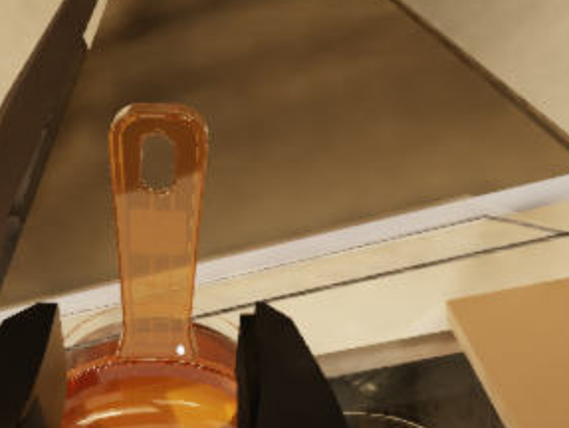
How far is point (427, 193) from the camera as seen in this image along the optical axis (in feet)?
0.776

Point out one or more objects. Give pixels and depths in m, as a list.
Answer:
- translucent amber pot (169, 252): 0.127 m

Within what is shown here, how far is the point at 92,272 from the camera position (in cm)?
23.4

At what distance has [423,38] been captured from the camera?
13.95 inches

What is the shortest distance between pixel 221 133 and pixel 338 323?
0.165 m

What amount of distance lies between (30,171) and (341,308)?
0.768 feet

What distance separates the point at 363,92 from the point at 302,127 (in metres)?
0.044

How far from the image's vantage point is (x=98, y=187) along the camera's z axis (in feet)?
0.963

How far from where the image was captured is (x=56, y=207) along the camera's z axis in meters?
0.286

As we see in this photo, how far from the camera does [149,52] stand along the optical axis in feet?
1.494

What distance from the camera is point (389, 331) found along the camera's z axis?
19.0cm

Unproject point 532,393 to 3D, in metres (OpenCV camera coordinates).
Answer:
(0.064, 0.049, 0.156)

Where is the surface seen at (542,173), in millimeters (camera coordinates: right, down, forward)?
(99, -16, 234)

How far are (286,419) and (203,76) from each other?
0.331m

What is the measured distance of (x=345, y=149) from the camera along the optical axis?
0.274m
